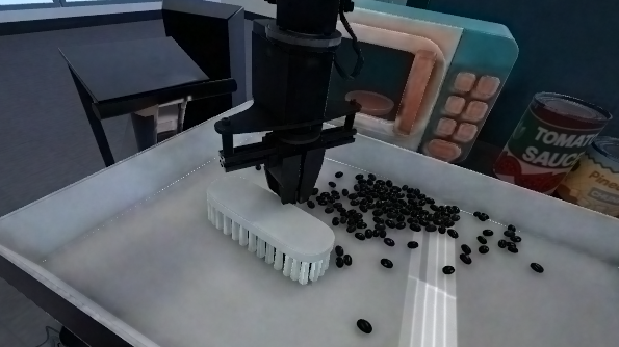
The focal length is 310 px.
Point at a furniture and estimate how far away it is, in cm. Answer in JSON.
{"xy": [146, 118], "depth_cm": 69.2}
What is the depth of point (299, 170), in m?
0.201
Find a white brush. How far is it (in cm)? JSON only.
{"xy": [252, 214], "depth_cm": 20.5}
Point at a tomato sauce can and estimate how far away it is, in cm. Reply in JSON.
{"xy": [548, 158], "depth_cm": 29.3}
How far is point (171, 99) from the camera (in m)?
0.703
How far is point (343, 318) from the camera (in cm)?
18.6
